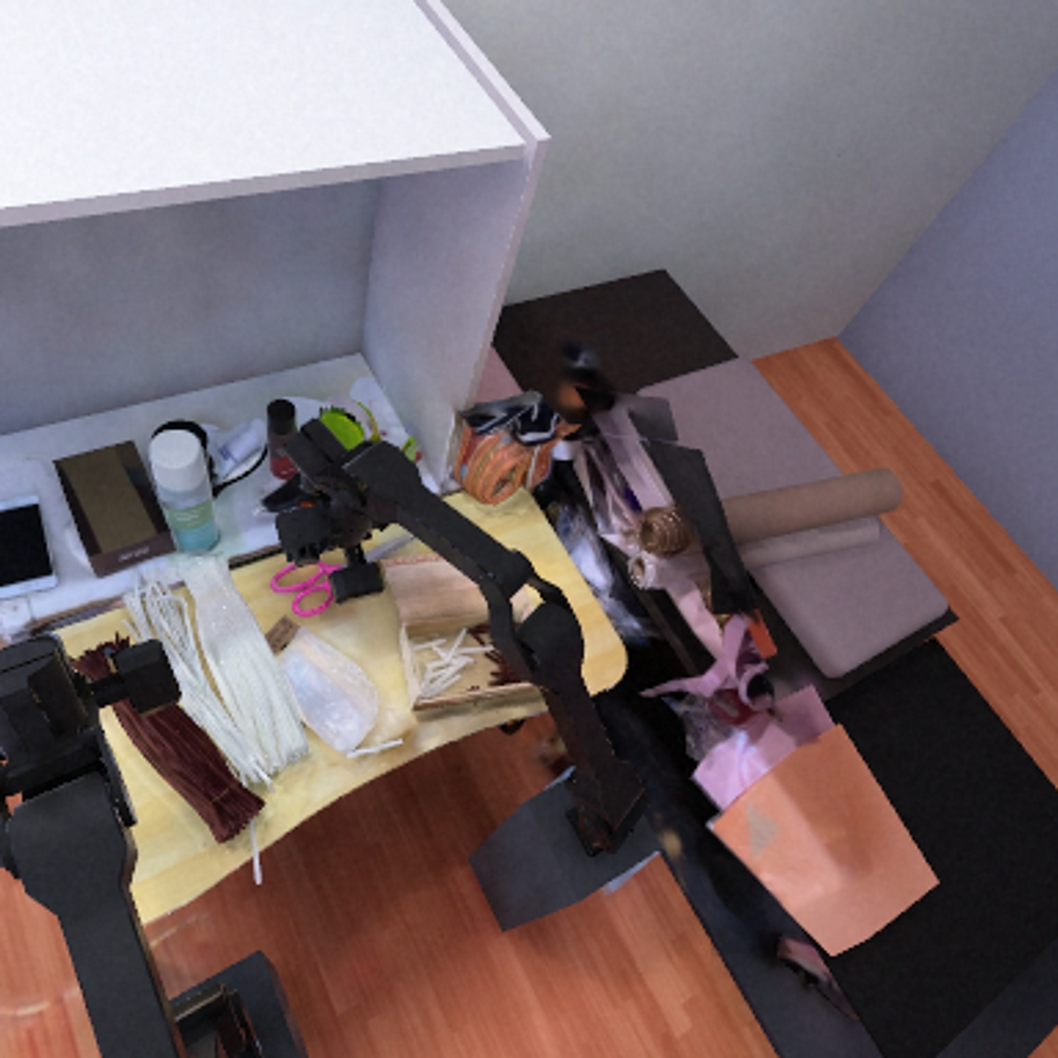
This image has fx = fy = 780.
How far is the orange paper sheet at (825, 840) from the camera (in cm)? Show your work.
Real span ≈ 26.3 cm
Edges: (768, 768), (889, 919)
Span in the image = √((889 - 768)² + (919 - 768)²) = 193 px
Distance = focal length × real span / span in the image = 780 × 26.3 / 193 = 106.3 cm
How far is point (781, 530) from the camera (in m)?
1.189
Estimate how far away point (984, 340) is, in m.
2.107
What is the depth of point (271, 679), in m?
1.003
